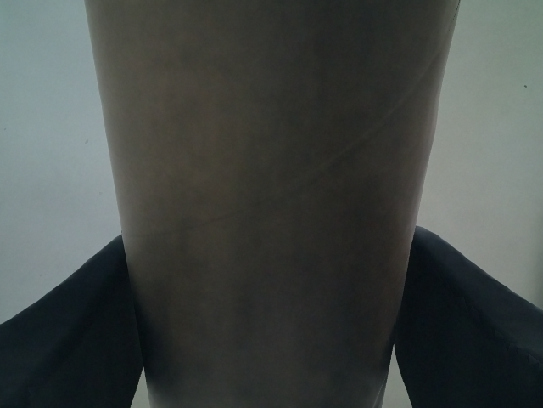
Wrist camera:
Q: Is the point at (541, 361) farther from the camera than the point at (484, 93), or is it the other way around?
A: The point at (484, 93)
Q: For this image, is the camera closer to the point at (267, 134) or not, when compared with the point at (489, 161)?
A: Yes
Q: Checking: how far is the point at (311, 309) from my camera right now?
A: Around 0.086 metres
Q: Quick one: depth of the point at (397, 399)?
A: Around 0.409 metres
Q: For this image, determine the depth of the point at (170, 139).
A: Around 0.073 metres
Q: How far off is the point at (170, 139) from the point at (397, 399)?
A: Around 0.375 metres
